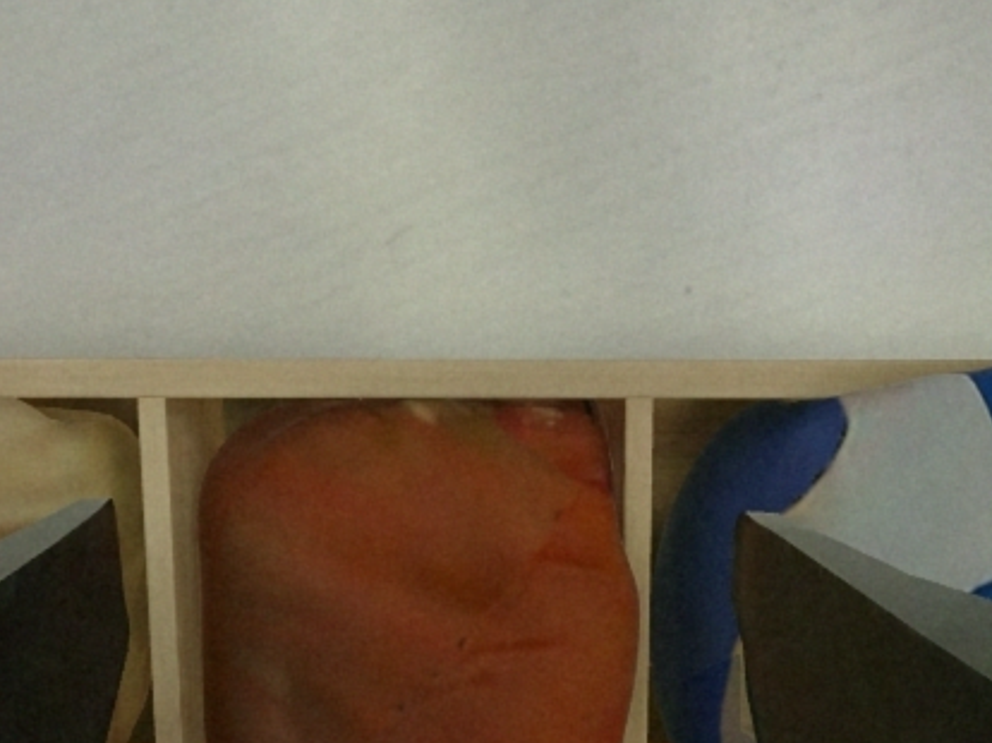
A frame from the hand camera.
From the hand's current position, the surface at 324,236 is to the left.
The lateral offset of the surface at 204,20 from the gripper fingertips is 0.043 m to the left.
With respect to the gripper tips, the lateral displacement of the rust-red folded underwear seen at 470,583 is 0.006 m to the right.
Depth-wise, along the approach, the rust-red folded underwear seen at 470,583 lies in front of the fingers by 0.058 m.
The axial distance from the jaws to the surface at 204,20 is 0.117 m.
Seen from the wrist camera, the surface at 324,236 sits off the gripper axis vertically, at 0.047 m up.
The remaining forward travel before the fingers are even with the surface at 324,236 is 0.116 m.
